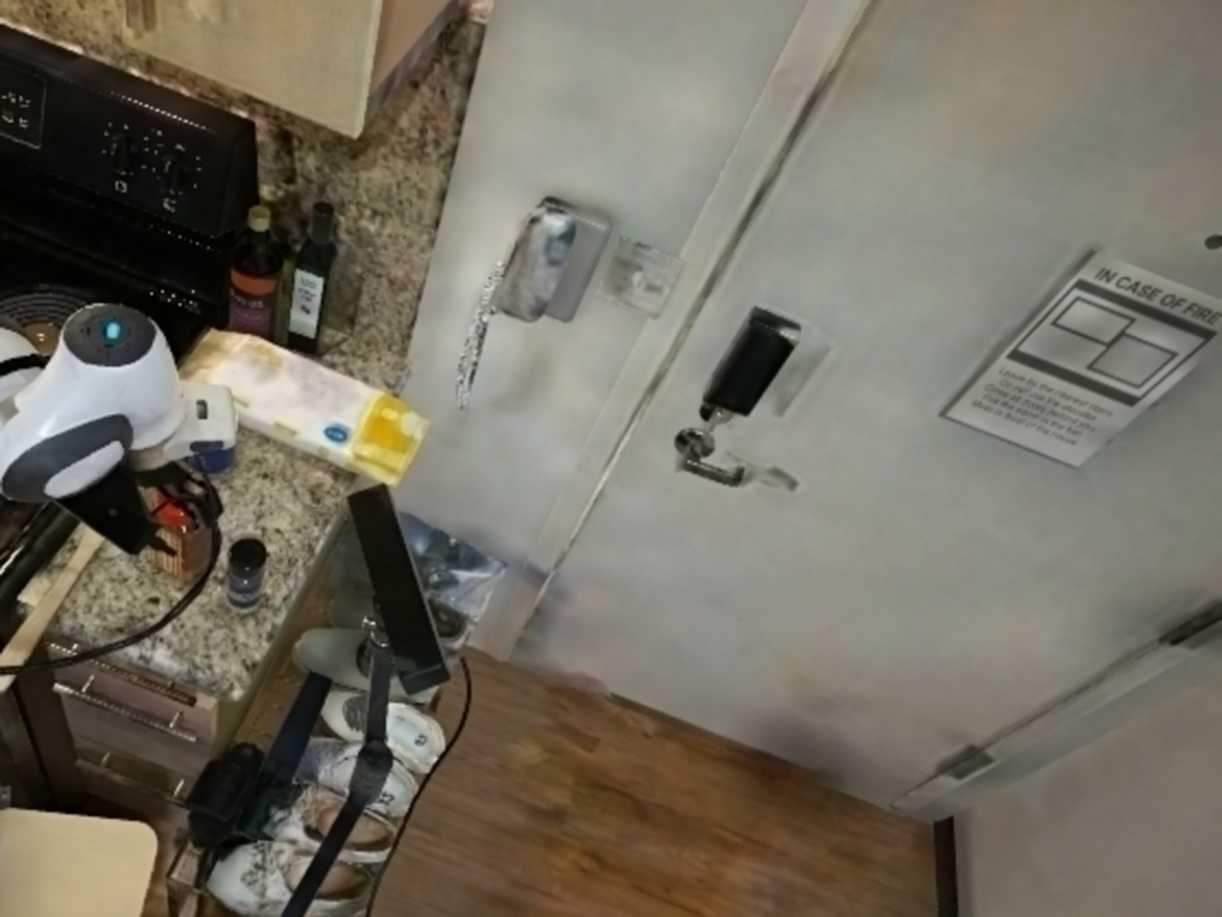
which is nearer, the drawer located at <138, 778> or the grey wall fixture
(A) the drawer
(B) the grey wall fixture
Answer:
(B)
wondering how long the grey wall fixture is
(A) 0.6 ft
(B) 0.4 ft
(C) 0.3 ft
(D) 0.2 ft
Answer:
(A)
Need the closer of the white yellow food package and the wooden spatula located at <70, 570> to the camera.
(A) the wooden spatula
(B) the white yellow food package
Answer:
(A)
